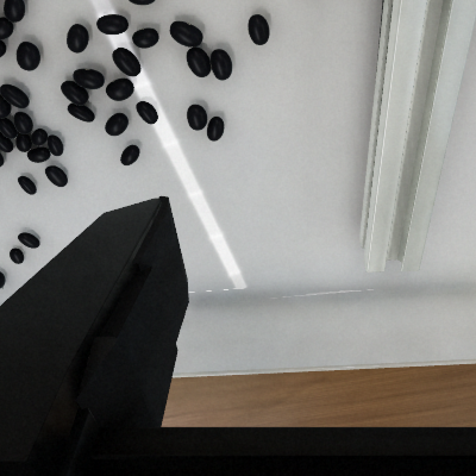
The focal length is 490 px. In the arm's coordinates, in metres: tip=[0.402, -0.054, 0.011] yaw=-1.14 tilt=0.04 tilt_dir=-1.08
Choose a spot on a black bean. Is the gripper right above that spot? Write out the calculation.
Black bean: at (260, 29)
Going straight down, the gripper lands at: (312, 64)
Gap right in the picture ≈ -0.015 m
Gap up in the picture ≈ 0.012 m
Picture right, in the arm's axes = (cos(yaw), sin(yaw)) = (cos(-1.14), sin(-1.14)) = (0.418, -0.909)
Picture up, in the arm's axes = (-sin(yaw), cos(yaw)) = (0.909, 0.418)
Move = gap right × picture right + gap up × picture up = -0.015 × (0.418, -0.909) + 0.012 × (0.909, 0.418) = (0.005, 0.019) m
Target = tip + move = (0.402, -0.054) + (0.005, 0.019) = (0.407, -0.035) m
Distance to move = √(0.005² + 0.019²) = 0.01965 m
Lined up (within 0.02 m)? 0.01965 < 0.02, so yes
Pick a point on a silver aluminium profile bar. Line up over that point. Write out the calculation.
Silver aluminium profile bar: at (413, 43)
Going straight down, the gripper lands at: (312, 64)
Gap right in the picture ≈ 0.025 m
Gap up in the picture ≈ 0.015 m
Picture right, in the arm's axes = (cos(yaw), sin(yaw)) = (cos(-1.14), sin(-1.14)) = (0.418, -0.909)
Picture up, in the arm's axes = (-sin(yaw), cos(yaw)) = (0.909, 0.418)
Move = gap right × picture right + gap up × picture up = 0.025 × (0.418, -0.909) + 0.015 × (0.909, 0.418) = (0.024, -0.016) m
Target = tip + move = (0.402, -0.054) + (0.024, -0.016) = (0.426, -0.070) m
Distance to move = √(0.024² + (-0.016)²) = 0.029 m
Lined up before the move (within 0.02 m)? 0.029 ≥ 0.02, so no
